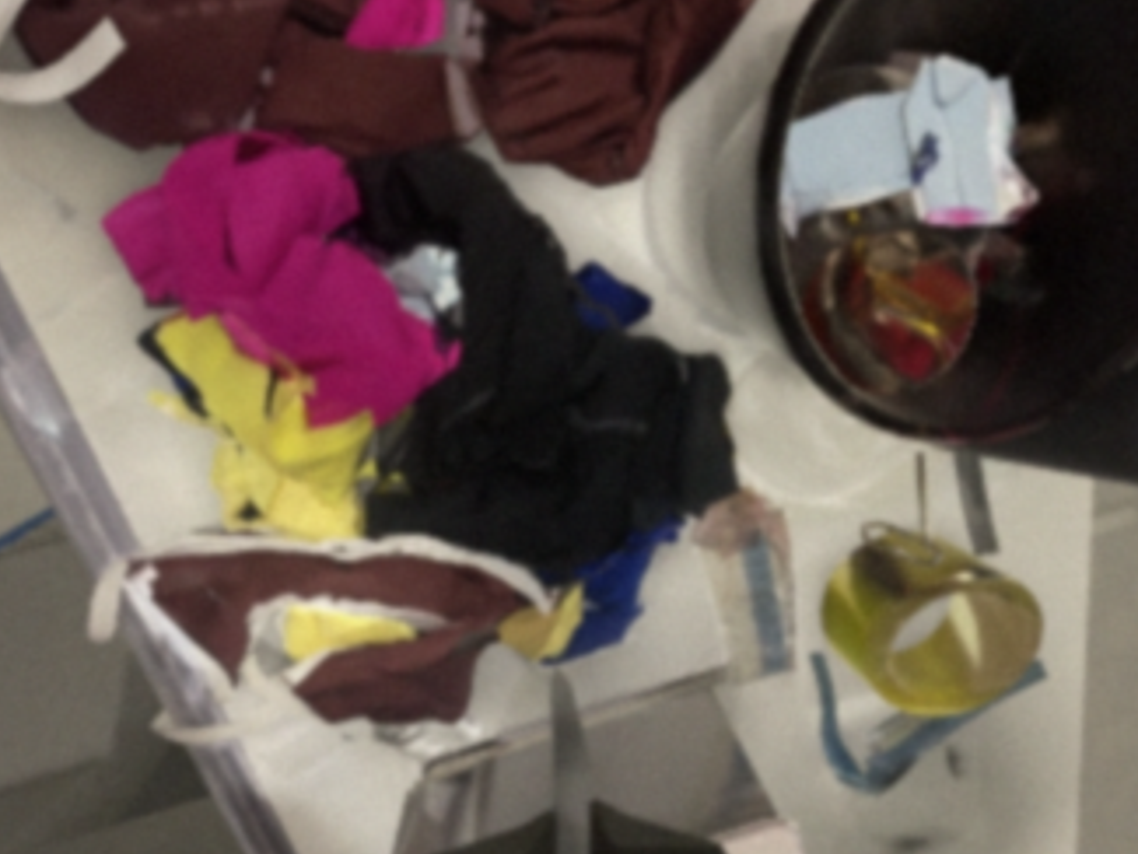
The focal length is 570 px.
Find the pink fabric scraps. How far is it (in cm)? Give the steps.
Pixel: (274, 201)
Edge pixels: (185, 148), (355, 405)
Span in the image = √((355 - 185)² + (405 - 148)²) = 308 px
Actual span ≈ 10.7 cm
Distance = focal length × actual span / span in the image = 570 × 10.7 / 308 = 19.8 cm
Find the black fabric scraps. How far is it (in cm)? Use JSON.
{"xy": [551, 484], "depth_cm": 22.0}
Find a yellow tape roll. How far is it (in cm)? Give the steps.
Pixel: (859, 589)
Edge pixels: (885, 699), (969, 553)
Span in the image = √((969 - 885)² + (699 - 553)²) = 168 px
Actual span ≈ 9.0 cm
Distance = focal length × actual span / span in the image = 570 × 9.0 / 168 = 30.5 cm
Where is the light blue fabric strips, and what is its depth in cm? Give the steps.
Pixel: (821, 169)
Edge pixels: (826, 112), (862, 202)
Span in the image = √((862 - 826)² + (202 - 112)²) = 97 px
Actual span ≈ 3.4 cm
Distance = focal length × actual span / span in the image = 570 × 3.4 / 97 = 20.0 cm
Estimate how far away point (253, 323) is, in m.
0.227
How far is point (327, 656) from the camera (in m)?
0.273
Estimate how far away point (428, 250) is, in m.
0.215
